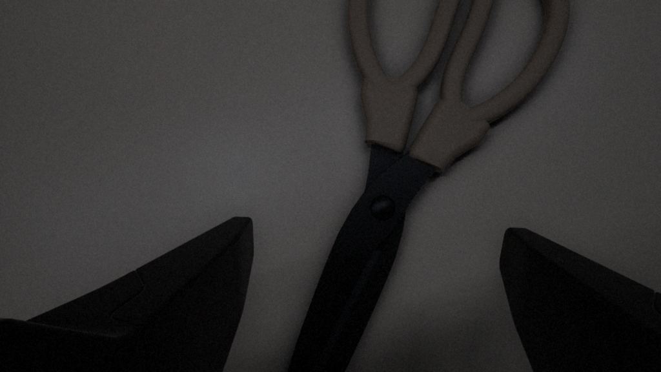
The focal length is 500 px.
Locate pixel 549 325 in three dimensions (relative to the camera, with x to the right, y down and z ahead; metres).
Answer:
(0.039, 0.025, 0.090)

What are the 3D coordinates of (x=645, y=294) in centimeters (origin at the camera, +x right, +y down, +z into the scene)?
(4.9, 1.7, 7.7)

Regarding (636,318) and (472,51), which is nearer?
(636,318)

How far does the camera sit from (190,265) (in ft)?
0.268

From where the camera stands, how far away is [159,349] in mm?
68

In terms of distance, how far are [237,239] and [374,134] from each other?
0.219 ft

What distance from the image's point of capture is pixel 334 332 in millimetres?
143

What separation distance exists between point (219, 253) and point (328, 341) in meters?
0.067

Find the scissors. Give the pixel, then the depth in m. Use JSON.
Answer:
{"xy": [355, 285], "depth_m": 0.145}

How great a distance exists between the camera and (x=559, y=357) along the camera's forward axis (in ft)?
0.284

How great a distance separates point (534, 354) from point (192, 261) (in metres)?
0.066

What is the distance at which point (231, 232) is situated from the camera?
0.099 meters

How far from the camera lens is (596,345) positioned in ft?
0.250

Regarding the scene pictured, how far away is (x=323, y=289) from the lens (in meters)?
0.145

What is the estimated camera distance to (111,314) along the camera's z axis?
6.6 centimetres

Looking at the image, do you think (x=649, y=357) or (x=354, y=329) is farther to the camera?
(x=354, y=329)
